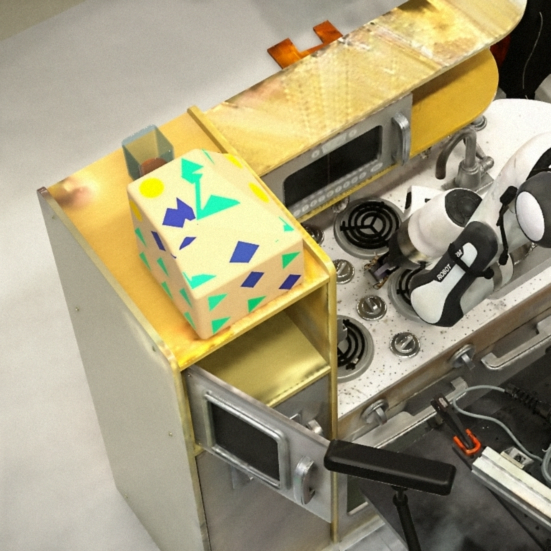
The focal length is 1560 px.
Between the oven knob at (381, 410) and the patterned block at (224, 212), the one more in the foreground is the patterned block.
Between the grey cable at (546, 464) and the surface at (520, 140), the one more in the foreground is the grey cable at (546, 464).
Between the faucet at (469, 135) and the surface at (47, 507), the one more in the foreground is the faucet at (469, 135).
